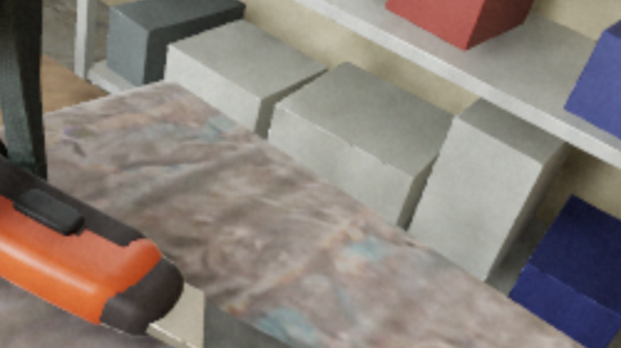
Question: Compared with the spot at <239, 336>, is the spot at <468, 182> farther from the camera? Reply YES or NO.
Answer: YES

Question: the depth at the spot at <483, 229>? A rough figure will do.
Answer: About 1.4 m

Question: Which is nearest the camera out of the spot at <247, 65> and the spot at <577, 43>?
Answer: The spot at <577, 43>

